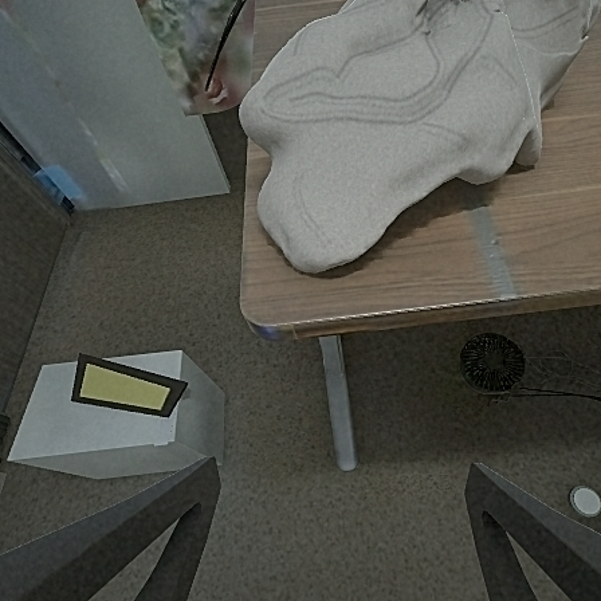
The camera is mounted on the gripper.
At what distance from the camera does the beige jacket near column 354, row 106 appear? around 0.302 metres
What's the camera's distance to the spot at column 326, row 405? around 1.109 metres
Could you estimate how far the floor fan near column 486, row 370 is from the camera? around 0.994 metres
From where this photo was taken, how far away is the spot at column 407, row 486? around 0.890 metres
